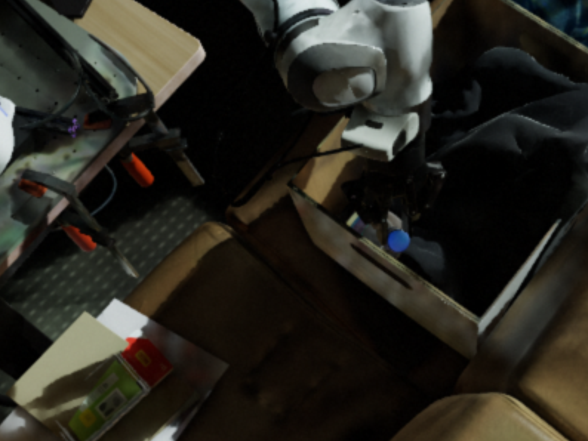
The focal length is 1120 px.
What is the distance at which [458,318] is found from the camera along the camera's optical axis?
1411 millimetres

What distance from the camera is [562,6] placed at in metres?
1.789

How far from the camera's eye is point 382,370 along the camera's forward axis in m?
1.620

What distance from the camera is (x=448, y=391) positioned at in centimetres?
161.2

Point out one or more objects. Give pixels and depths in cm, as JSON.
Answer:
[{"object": "red green packet", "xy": [142, 360], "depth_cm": 162.5}, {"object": "flat beige box", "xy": [45, 395], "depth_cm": 163.5}]

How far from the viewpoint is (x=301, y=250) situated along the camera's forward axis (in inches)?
67.69

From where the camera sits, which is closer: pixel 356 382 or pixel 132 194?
pixel 356 382

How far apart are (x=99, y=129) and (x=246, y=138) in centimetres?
87.1

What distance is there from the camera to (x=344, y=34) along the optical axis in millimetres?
1211

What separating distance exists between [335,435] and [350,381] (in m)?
0.081

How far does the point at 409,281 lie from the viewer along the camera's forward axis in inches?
55.95

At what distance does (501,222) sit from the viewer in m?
1.452

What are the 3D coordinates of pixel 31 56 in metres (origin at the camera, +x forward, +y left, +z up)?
(1.631, 0.376, 0.235)

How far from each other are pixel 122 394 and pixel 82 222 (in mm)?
250

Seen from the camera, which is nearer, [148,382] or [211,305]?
[148,382]

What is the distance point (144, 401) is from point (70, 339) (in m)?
0.160

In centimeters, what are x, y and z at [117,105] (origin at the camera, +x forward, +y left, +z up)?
(151.8, 23.6, 15.4)

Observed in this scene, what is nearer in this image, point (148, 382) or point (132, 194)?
point (148, 382)
